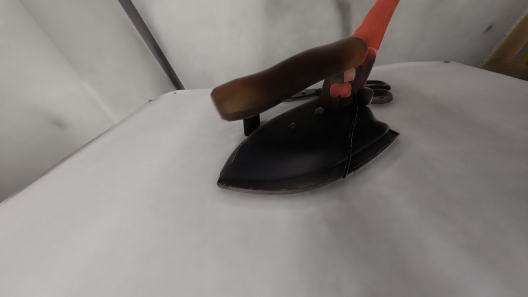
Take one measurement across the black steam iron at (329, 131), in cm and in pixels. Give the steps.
True span ≈ 12.5 cm
Edges: (289, 57), (352, 173)
Span in the image = √((352 − 289)² + (173 − 57)²) = 132 px
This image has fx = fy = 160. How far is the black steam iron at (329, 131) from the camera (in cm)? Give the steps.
Distance = focal length × true span / span in the image = 160 × 12.5 / 132 = 15.2 cm
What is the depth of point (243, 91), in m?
0.12
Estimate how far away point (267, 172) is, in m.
0.16
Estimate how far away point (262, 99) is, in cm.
12.9
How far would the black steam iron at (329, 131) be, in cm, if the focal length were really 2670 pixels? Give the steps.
Distance = focal length × true span / span in the image = 2670 × 12.5 / 132 = 252.8 cm
